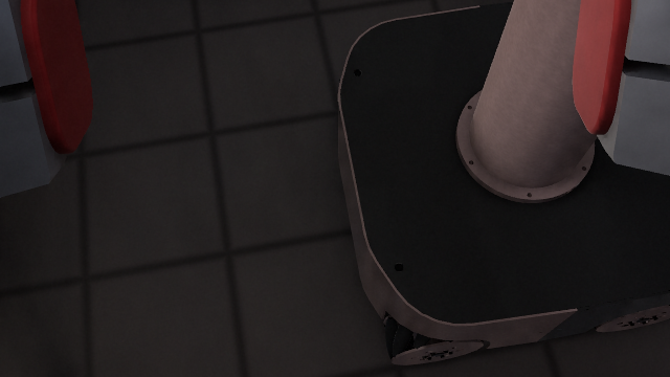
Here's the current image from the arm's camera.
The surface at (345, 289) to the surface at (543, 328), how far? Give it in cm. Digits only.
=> 33.7
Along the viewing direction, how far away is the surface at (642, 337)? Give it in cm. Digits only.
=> 107.1
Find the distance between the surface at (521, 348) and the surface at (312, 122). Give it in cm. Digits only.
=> 54.7
